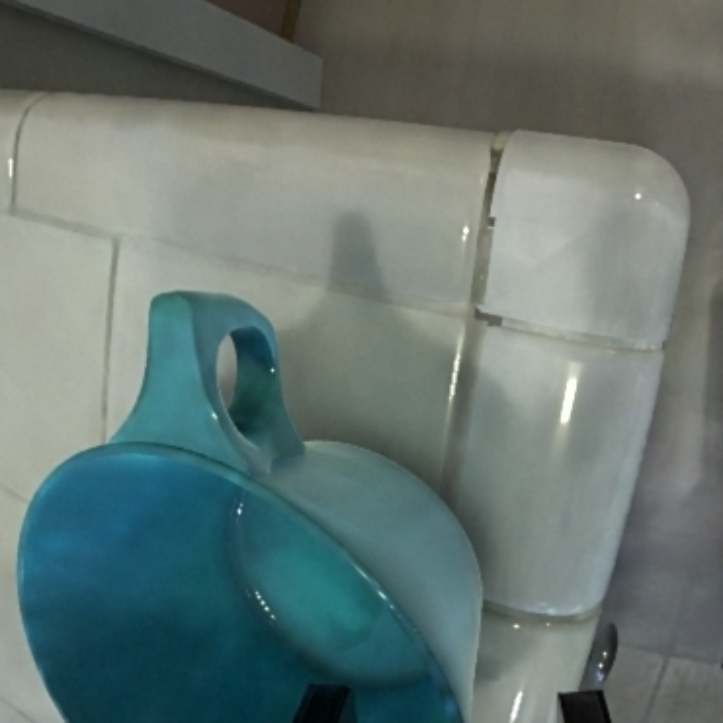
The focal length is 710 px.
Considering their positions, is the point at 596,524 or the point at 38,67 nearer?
the point at 596,524

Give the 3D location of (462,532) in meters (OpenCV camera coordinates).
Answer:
(0.022, 0.039, 0.156)

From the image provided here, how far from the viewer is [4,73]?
0.62 metres

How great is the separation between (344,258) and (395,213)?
17 millimetres

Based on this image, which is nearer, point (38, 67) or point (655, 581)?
point (38, 67)

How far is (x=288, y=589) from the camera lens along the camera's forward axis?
181 mm

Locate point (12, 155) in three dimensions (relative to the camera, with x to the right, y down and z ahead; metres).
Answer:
(-0.116, -0.061, 0.205)

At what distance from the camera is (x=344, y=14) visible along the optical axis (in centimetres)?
112.0

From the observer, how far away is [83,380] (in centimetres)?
20.4

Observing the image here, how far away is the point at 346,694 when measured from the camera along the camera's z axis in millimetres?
105

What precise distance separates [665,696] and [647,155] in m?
1.23

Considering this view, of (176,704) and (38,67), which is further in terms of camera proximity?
(38,67)

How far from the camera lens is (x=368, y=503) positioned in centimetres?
12.6

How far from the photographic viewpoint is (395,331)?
0.522ft

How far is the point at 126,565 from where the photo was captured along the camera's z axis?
0.513 feet

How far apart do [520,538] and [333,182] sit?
3.57 inches

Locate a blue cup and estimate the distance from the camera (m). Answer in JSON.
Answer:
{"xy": [229, 532], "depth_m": 0.183}

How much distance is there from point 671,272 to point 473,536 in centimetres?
7.4
